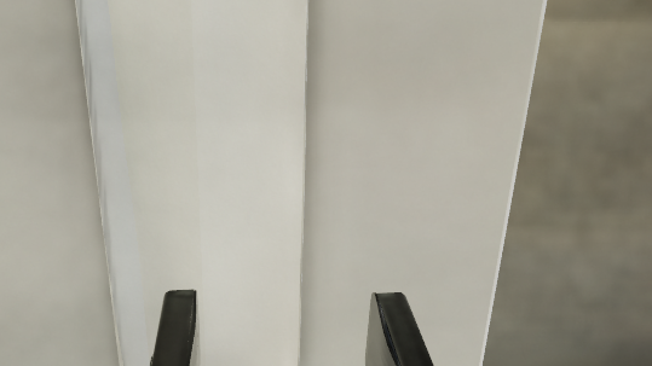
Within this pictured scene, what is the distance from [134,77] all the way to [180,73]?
18 millimetres

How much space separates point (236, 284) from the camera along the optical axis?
0.973ft

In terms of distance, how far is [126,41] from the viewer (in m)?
0.25

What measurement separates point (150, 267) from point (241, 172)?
0.209 ft

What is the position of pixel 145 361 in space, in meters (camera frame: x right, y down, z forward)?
(-0.089, 0.088, 0.314)

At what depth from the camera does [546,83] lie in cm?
45.4

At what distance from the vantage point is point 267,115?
0.26m

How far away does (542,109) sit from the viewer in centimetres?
46.2

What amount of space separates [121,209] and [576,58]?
1.024 ft

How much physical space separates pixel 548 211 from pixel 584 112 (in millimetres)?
75

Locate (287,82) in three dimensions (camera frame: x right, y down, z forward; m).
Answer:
(-0.016, -0.039, 0.259)

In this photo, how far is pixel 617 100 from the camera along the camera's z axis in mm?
465

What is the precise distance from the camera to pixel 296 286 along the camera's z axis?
0.30m

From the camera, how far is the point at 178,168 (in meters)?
0.27

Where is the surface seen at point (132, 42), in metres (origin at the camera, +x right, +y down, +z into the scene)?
(-0.074, -0.053, 0.246)

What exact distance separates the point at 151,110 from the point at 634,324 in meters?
0.45

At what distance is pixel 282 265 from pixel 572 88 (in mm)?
259

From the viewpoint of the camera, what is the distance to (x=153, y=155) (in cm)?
26.6
